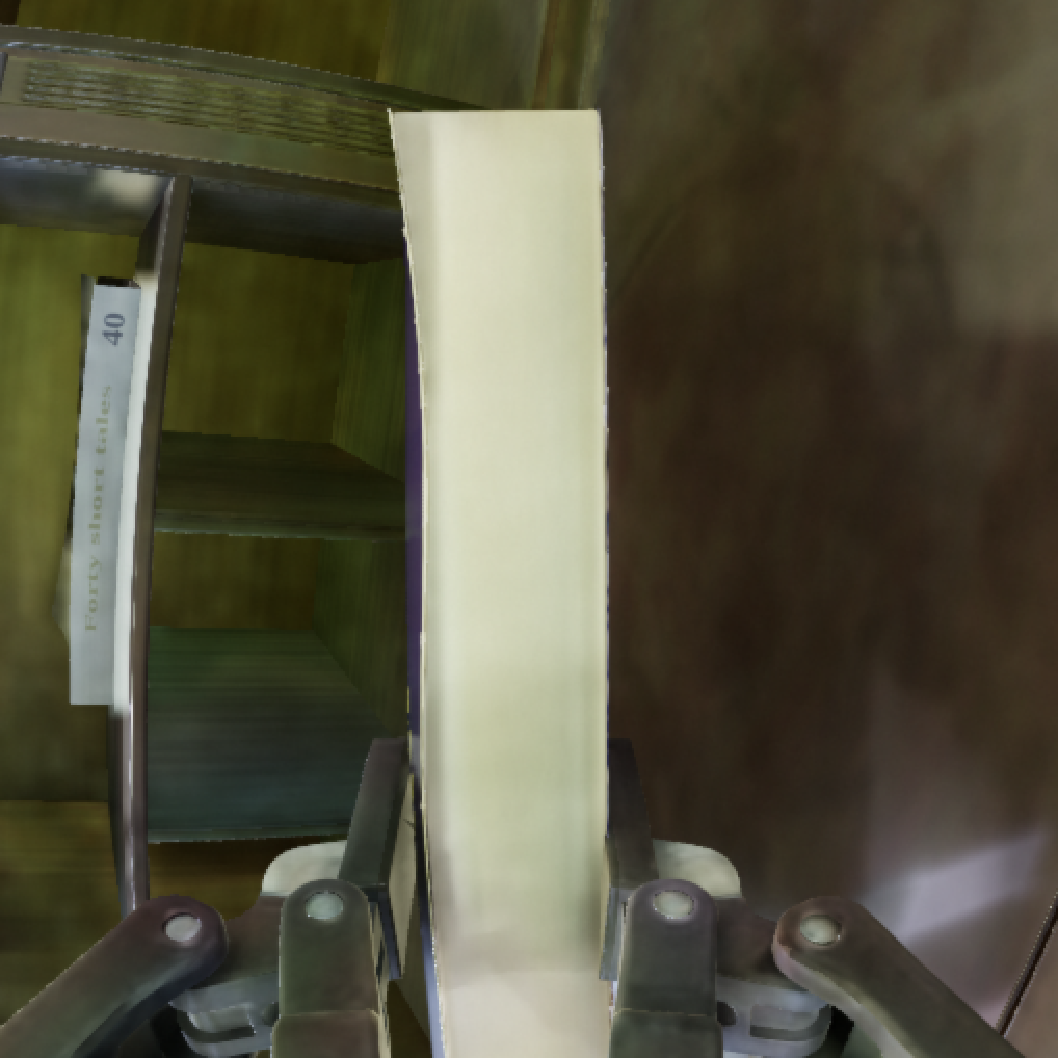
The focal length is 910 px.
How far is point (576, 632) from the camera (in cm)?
12.7
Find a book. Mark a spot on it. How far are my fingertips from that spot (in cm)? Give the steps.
Where the fingertips would meet: pixel (502, 782), depth ≈ 15.6 cm
Book: pixel (514, 1011), depth ≈ 12.5 cm
Ahead = object depth - fingertip depth = 12.5 - 15.6 = -3.1 cm
Right of the fingertips ≈ 0.2 cm
Down from the fingertips ≈ 2.9 cm
Distance = sqrt(ahead^2 + right^2 + down^2) = sqrt((-3.1)^2 + 0.2^2 + 2.9^2) = 4.2 cm
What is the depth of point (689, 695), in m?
0.24
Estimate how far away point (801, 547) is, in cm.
20.6
